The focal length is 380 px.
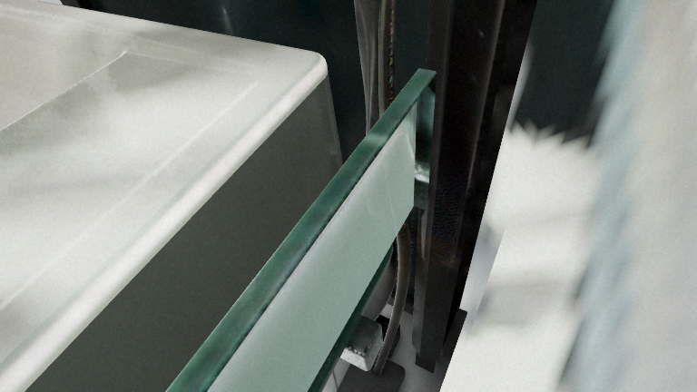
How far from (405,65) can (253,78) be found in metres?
0.325

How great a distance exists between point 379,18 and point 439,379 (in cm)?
77.3

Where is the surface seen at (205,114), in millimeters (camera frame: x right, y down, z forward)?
(-61, -34, 162)

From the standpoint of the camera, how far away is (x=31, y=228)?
128 mm

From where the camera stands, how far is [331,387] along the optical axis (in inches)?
32.96

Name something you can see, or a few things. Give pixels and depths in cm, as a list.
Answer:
- green glass strip [390, 181]: 22.1 cm

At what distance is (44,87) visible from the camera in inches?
10.64

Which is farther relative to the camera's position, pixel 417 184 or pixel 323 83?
pixel 417 184

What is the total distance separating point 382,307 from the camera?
0.703 metres

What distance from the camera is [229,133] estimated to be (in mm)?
145

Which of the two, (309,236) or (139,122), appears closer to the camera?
(309,236)

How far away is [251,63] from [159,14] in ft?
1.831

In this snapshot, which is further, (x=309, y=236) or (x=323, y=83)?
(x=323, y=83)

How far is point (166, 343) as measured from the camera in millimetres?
137

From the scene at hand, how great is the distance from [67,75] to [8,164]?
0.128 meters

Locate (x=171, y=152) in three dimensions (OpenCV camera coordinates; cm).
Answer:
(-6.8, -1.7, 14.6)

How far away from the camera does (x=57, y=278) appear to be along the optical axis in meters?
0.108

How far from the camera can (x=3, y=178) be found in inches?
5.82
